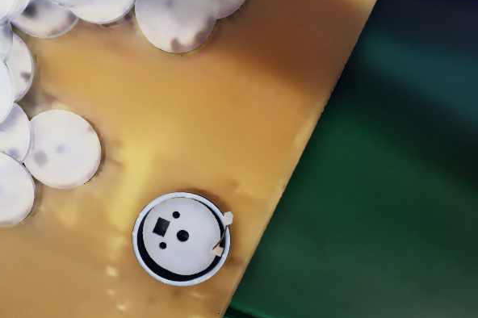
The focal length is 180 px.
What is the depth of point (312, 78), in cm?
12.9
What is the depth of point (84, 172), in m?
0.126
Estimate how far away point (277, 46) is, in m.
0.126
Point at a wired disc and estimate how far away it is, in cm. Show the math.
Location: (205, 231)
Edges: (143, 222), (223, 249)
Size in pixels = √((223 − 143)² + (249 − 222)²) = 84 px
True size ≈ 5.8 cm
Depth = focal length × true size ÷ size in pixels = 180 × 5.8 ÷ 84 = 12.4 cm
